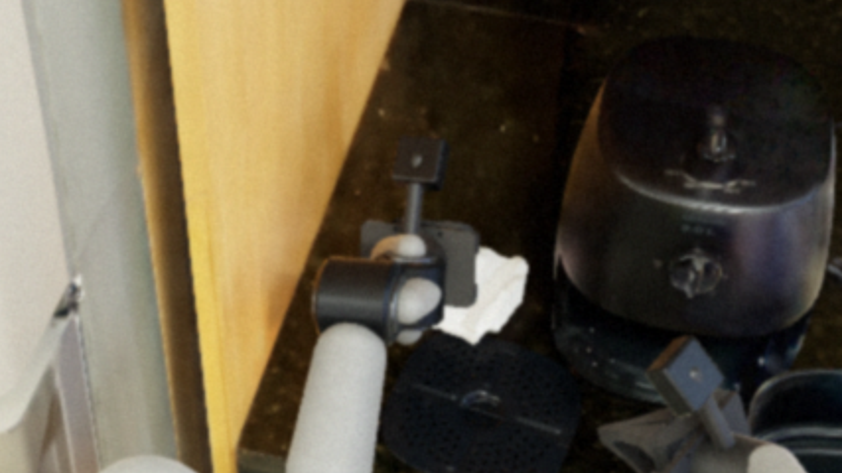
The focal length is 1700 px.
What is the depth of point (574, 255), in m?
1.382
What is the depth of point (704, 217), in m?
1.291
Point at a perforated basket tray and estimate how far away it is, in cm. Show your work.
Location: (497, 397)
Endpoints: (396, 380), (569, 449)
Span in pixels = sqrt((569 - 396)^2 + (449 - 380)^2) = 186 px
Real span ≈ 16.1 cm
Depth = focal length * real span / span in pixels = 1700 * 16.1 / 186 = 147.2 cm
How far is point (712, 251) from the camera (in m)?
1.305
